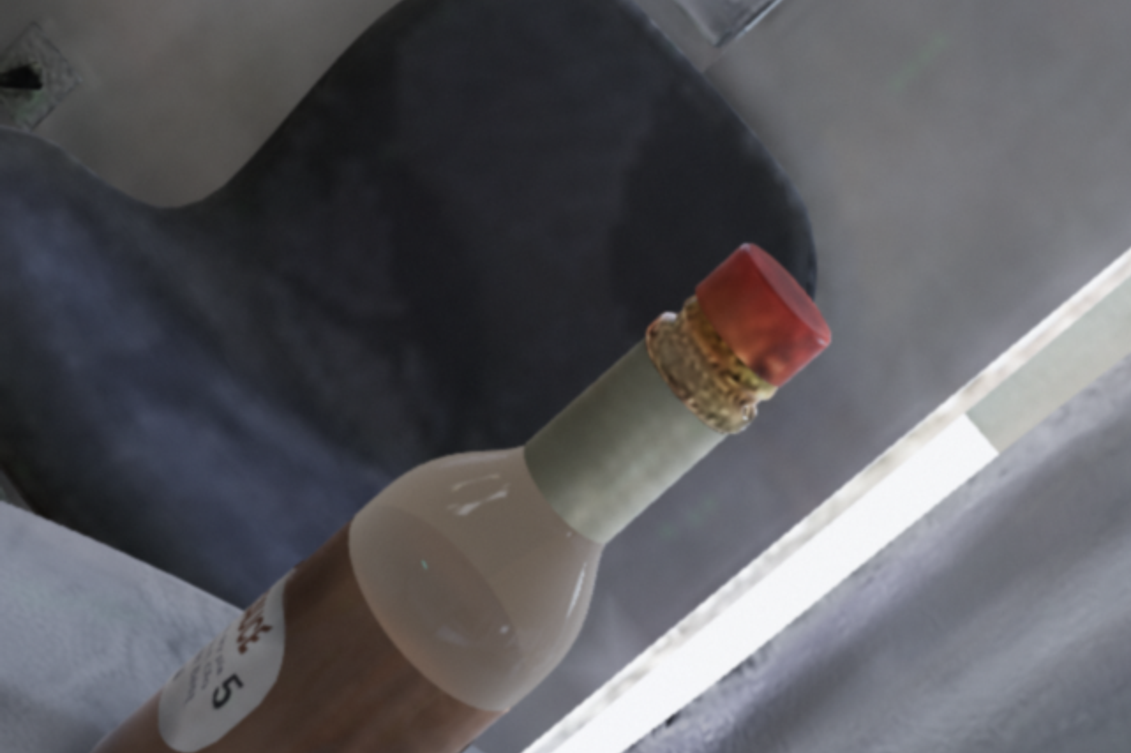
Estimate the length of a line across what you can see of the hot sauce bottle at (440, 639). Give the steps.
Actual span ≈ 4.7 cm
Edge pixels: (341, 527), (505, 712)
Span in pixels = √((505 - 341)² + (712 - 527)²) = 247 px
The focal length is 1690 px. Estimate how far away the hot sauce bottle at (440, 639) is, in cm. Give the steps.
Depth = focal length · actual span / span in pixels = 1690 · 4.7 / 247 = 32.2 cm
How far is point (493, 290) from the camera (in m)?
1.338
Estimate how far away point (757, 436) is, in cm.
145.9
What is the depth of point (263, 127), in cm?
156.3
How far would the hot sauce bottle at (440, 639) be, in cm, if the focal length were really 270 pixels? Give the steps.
Depth = focal length · actual span / span in pixels = 270 · 4.7 / 247 = 5.1 cm
